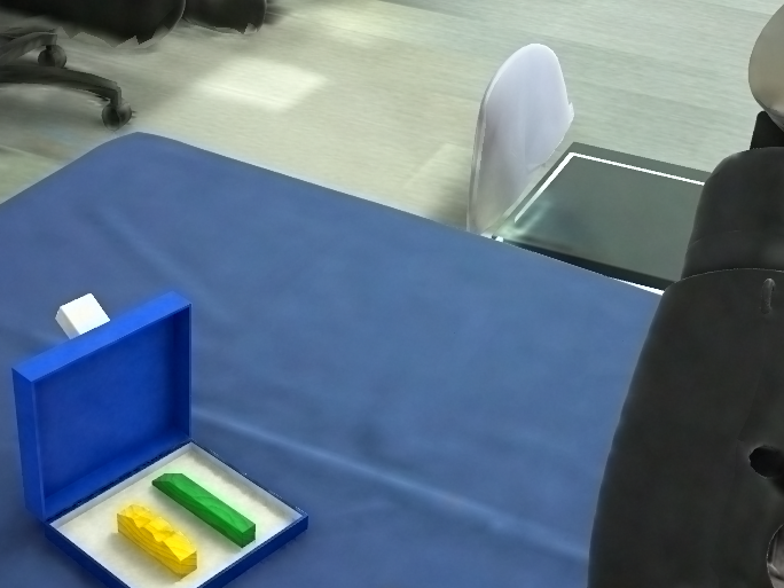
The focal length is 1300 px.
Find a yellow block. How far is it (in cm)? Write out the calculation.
Location: (174, 550)
Edges: (121, 511), (196, 568)
Span in pixels = sqrt((196 - 121)^2 + (568 - 511)^2) = 94 px
True span: about 5.5 cm
Distance from the camera = focal length * true span / span in pixels = 1300 * 5.5 / 94 = 76.1 cm
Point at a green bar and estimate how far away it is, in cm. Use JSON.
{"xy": [187, 494], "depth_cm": 75.0}
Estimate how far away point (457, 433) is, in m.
0.835
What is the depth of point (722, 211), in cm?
47.5
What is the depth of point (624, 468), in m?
0.457
